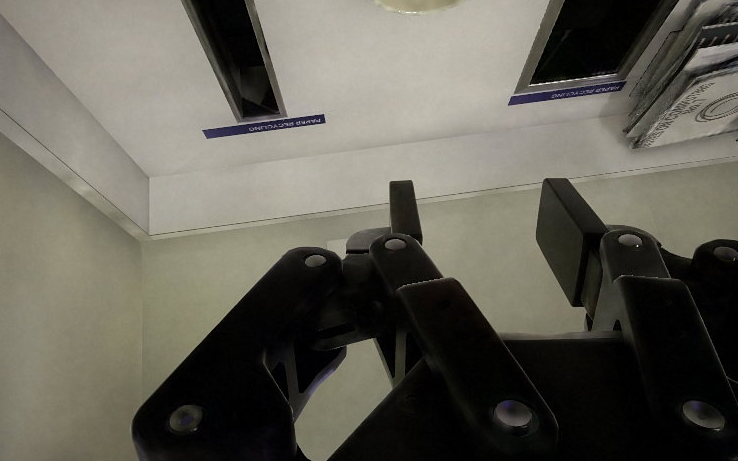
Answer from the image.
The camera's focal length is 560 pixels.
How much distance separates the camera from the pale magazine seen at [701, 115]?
~31 in.
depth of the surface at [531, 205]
~35 in.
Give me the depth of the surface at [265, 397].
~3 in.
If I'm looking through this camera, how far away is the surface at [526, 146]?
~36 in.
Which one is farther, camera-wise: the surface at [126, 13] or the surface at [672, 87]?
The surface at [672, 87].
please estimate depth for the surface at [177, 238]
~35 in.
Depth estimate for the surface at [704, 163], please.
~35 in.
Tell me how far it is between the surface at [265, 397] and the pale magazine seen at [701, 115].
~35 in.
